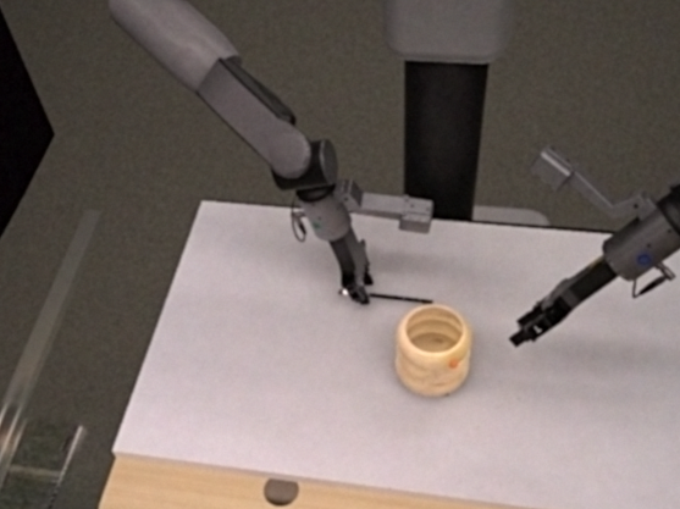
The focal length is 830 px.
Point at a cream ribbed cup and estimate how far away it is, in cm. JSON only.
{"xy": [431, 341], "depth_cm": 124.7}
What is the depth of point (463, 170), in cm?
138.7
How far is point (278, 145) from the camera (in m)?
1.05
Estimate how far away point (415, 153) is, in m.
1.37
